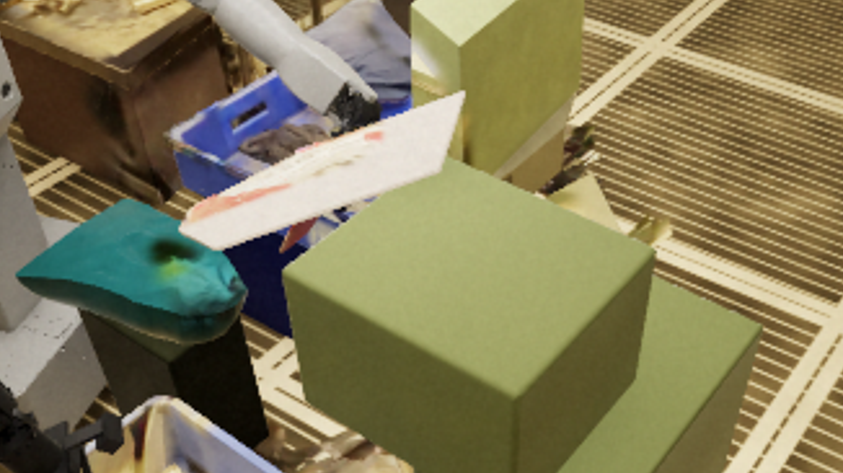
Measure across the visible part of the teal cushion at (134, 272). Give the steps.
Actual size ≈ 21.6 cm
Edge pixels: (118, 320), (157, 209)
Size in pixels = √((157 - 118)² + (320 - 209)²) = 118 px
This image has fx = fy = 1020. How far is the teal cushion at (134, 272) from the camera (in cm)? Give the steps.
Distance = focal length · actual size / size in pixels = 1020 · 21.6 / 118 = 186.7 cm
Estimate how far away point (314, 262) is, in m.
1.266
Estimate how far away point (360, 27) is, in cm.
226.3
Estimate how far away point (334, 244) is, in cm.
129.1
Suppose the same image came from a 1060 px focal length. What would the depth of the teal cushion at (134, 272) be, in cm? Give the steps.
Distance = focal length · actual size / size in pixels = 1060 · 21.6 / 118 = 194.0 cm
